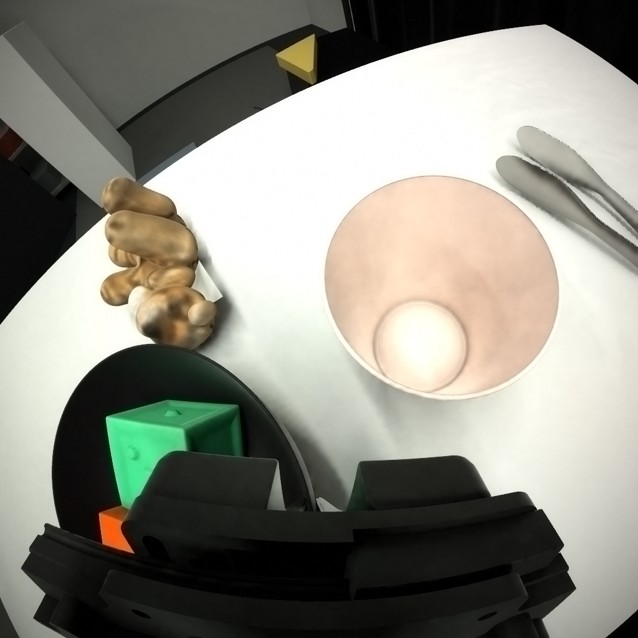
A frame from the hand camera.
camera-to-pinkish cup at (460, 287) distance: 0.175 m.
pixel (242, 412) distance from viewpoint: 0.188 m.
farther target (pixel (257, 602), pixel (365, 214)): Pixel (365, 214).
the brown striped plush toy at (151, 294) camera distance: 0.201 m.
deeper object, pixel (27, 435) vs pixel (9, 223): Pixel (9, 223).
